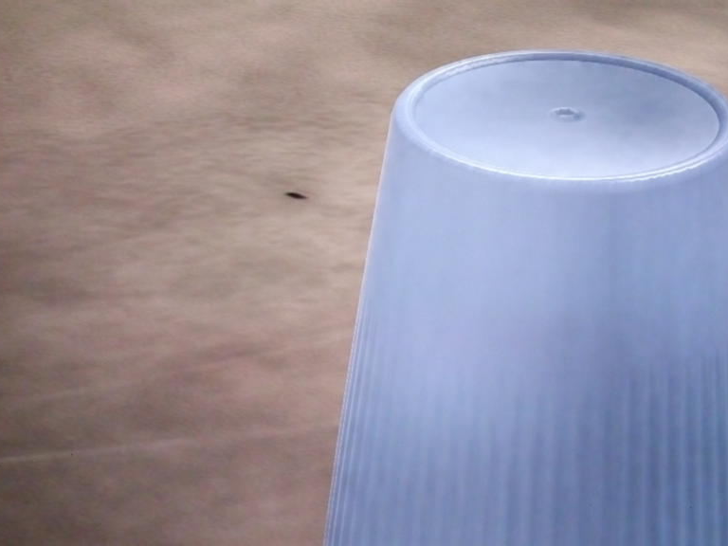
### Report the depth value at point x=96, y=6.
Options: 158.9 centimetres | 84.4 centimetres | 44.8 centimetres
84.4 centimetres

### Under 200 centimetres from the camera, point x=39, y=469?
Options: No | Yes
Yes

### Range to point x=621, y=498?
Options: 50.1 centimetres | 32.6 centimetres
50.1 centimetres

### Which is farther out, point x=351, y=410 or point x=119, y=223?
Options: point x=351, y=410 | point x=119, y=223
point x=119, y=223

